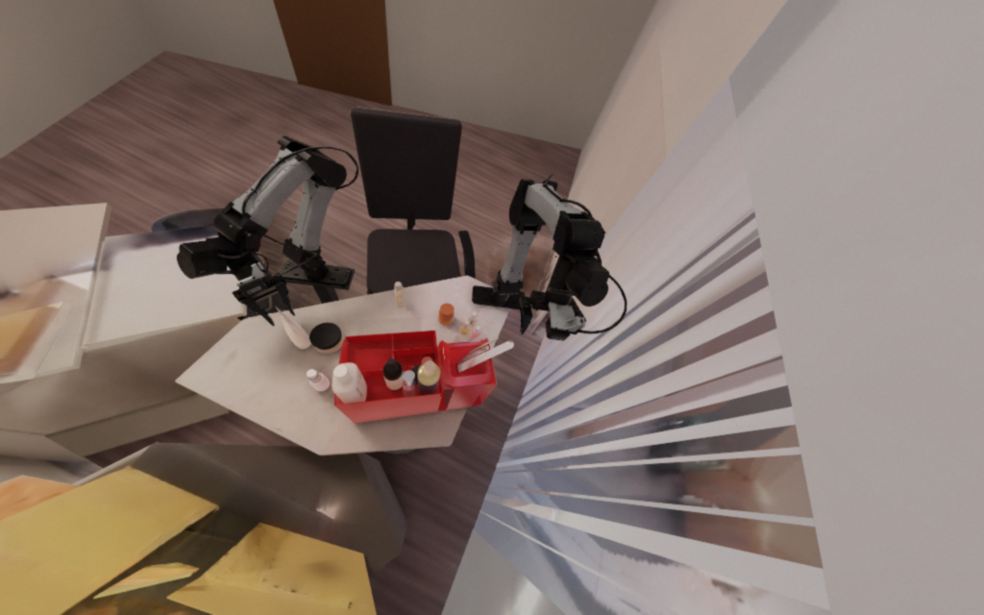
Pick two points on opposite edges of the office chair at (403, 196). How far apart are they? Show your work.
Actual size ≈ 41.8 cm
Opposite edges: (366, 200), (453, 191)
Size in the image = √((453 − 366)² + (200 − 191)²) = 87 px
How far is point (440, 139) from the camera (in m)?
1.194
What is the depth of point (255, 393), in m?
0.759
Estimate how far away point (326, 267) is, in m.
0.954
